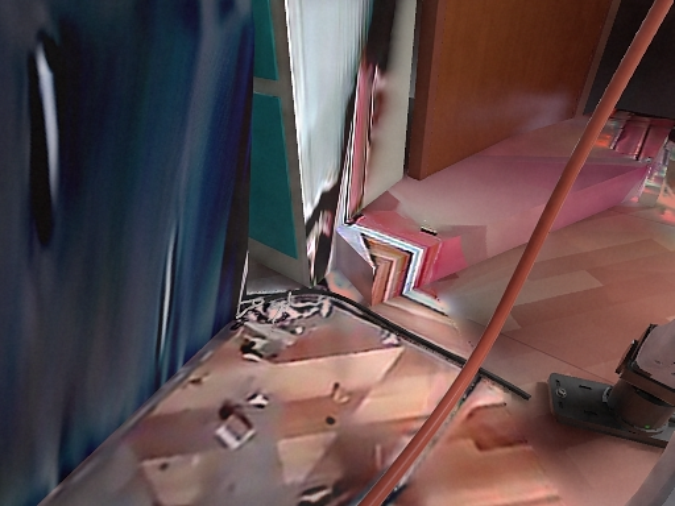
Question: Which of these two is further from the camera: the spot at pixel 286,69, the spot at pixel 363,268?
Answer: Given the spot at pixel 286,69 and the spot at pixel 363,268, the farther one from the lens is the spot at pixel 363,268.

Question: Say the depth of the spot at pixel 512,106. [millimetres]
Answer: The depth of the spot at pixel 512,106 is 1032 mm.

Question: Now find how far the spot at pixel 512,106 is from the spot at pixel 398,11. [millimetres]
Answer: The distance of the spot at pixel 398,11 from the spot at pixel 512,106 is about 492 mm.

